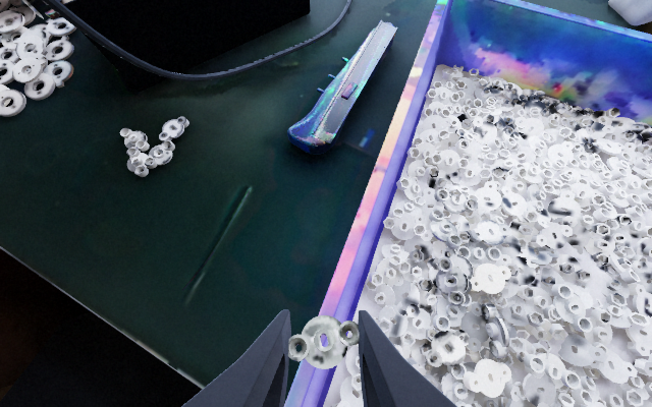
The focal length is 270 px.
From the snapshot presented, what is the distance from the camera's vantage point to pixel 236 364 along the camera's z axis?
67mm

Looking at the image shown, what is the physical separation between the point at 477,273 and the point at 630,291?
0.10 m

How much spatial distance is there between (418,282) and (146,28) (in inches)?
11.03

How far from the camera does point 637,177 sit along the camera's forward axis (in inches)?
8.08

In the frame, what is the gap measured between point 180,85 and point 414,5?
10.12 inches

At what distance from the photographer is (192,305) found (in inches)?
7.73

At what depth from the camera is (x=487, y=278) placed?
169 mm

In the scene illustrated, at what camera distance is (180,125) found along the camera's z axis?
0.779 ft

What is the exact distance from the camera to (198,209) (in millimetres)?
219

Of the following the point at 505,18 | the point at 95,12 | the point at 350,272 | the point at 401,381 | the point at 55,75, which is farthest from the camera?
the point at 55,75

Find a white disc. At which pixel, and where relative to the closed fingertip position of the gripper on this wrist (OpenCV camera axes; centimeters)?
(483, 278), offset (10.0, 0.0, 6.4)

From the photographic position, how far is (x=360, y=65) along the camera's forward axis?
243mm

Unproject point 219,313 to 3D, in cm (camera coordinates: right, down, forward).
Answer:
(-7.7, 8.0, 19.5)

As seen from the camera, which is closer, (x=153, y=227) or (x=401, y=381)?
(x=401, y=381)

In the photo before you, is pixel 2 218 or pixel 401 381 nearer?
pixel 401 381

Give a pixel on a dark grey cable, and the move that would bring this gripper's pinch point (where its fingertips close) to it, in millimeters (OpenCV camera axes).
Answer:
(76, 20), offset (-119, -134, 24)

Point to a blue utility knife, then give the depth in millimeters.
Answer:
[312,139], 220 millimeters

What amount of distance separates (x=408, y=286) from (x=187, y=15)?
272 millimetres

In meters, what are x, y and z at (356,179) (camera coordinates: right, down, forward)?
(0.025, -0.020, 0.227)

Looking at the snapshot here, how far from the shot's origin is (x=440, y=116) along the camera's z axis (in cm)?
21.6
